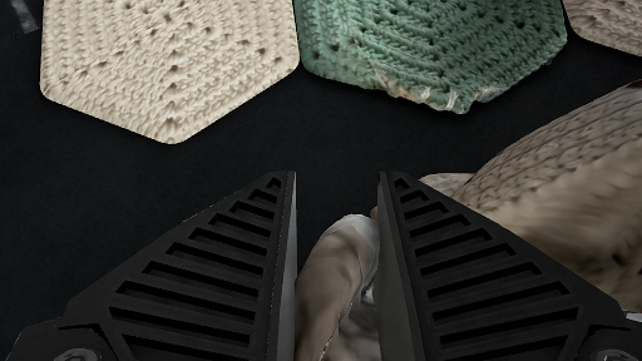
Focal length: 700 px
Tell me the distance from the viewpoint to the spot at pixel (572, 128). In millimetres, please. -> 236 mm
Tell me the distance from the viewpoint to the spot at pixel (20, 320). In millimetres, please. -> 351 mm
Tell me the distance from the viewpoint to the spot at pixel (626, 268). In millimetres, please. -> 224 mm
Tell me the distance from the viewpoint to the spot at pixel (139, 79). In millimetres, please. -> 405 mm
